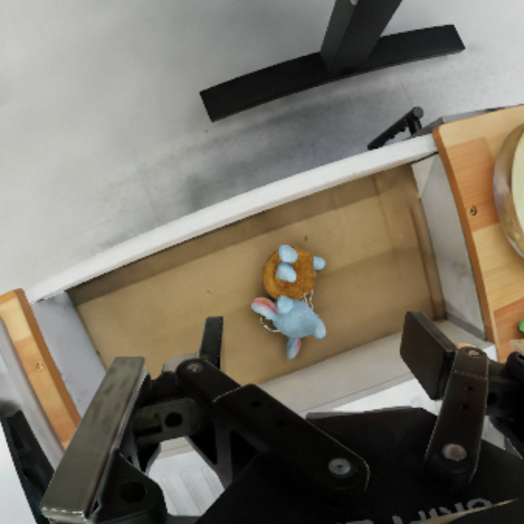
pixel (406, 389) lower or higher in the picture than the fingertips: Lower
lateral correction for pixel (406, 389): Right
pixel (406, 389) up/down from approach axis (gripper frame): Down by 0.084 metres
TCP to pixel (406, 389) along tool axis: 0.064 metres
